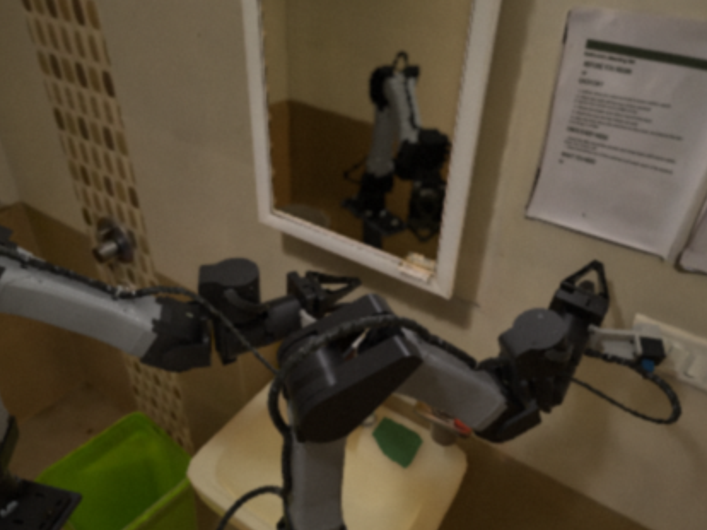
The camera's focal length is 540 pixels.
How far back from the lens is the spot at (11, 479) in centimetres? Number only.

80.0

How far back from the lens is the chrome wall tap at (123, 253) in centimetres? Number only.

157.9

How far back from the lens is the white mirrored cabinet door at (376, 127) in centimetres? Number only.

76.4

